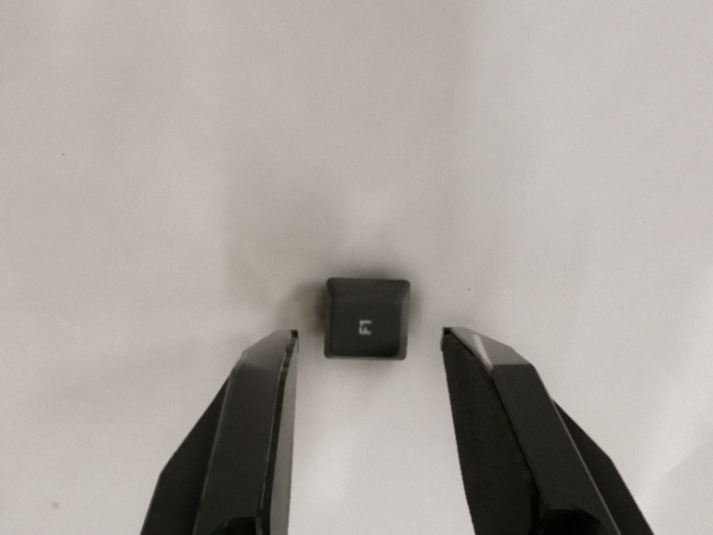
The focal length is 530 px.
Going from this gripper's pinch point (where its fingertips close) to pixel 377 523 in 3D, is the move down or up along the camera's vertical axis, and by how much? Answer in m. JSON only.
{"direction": "down", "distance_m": 0.048}

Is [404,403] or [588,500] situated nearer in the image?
[588,500]

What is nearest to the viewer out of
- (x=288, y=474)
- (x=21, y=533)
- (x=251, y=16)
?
(x=288, y=474)

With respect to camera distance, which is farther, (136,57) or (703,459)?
(703,459)

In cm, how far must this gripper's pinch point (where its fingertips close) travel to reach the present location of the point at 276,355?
2.9

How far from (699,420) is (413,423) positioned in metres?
0.071

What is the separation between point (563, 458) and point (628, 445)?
0.080 metres

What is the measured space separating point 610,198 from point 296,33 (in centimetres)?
7.7

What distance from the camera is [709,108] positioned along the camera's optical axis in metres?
0.115

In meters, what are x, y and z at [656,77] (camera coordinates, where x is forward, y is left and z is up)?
(0.113, -0.065, 0.041)

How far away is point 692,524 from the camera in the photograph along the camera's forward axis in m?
0.136

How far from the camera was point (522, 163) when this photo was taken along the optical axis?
11.6 centimetres

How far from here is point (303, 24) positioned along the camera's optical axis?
10.8 centimetres

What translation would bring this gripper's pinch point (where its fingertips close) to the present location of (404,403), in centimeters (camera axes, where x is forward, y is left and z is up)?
(1.3, -0.8, -1.7)

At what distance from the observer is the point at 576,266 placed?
12.1 cm

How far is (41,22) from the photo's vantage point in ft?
0.348

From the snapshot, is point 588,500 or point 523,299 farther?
point 523,299

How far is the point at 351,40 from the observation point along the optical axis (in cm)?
10.9

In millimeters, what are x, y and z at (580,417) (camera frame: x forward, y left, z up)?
(129, -55, -37)

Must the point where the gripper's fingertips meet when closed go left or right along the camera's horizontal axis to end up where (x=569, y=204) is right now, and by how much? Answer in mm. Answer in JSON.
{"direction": "right", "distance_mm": 44}

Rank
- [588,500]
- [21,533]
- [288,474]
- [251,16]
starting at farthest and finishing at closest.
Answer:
[21,533] → [251,16] → [288,474] → [588,500]

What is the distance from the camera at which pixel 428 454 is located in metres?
0.129

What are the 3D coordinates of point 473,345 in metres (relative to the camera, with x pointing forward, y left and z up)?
(0.094, -0.021, -0.014)

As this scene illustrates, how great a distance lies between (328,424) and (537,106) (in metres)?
0.087

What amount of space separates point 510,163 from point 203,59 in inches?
2.71

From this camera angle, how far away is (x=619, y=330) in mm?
125

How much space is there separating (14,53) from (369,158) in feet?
0.247
